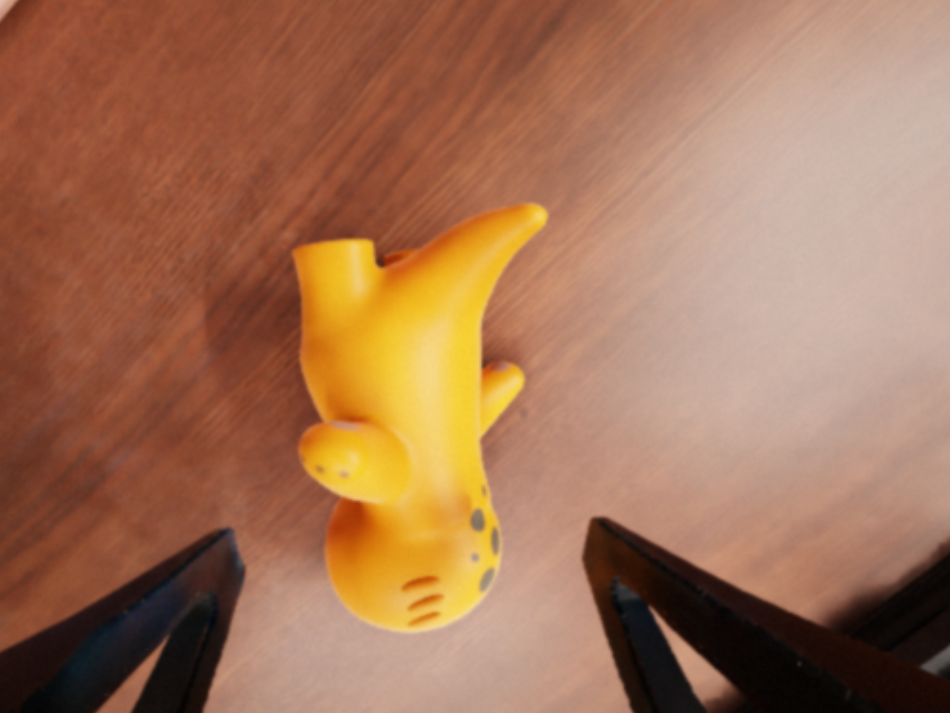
1. fingertips to point (99, 80), full move in tool frame pls
a: left by 11 cm; down by 12 cm; forward by 11 cm b: right by 11 cm; down by 12 cm; forward by 11 cm c: left by 11 cm; up by 12 cm; forward by 11 cm d: right by 11 cm; up by 12 cm; forward by 11 cm
c
2. how far is the hand from point (920, 622) at the finger tips
a: 210 cm b: 54 cm c: 106 cm d: 27 cm
d
